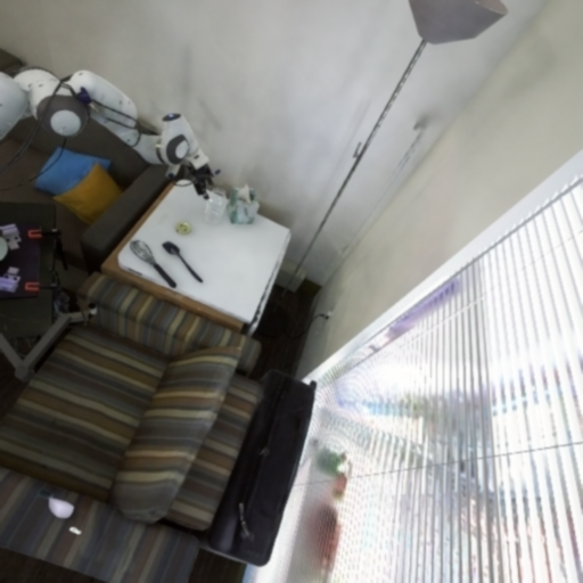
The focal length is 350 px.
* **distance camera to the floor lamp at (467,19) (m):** 0.82
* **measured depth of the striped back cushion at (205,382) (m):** 1.22
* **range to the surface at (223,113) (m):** 1.66
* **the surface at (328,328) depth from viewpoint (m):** 1.80
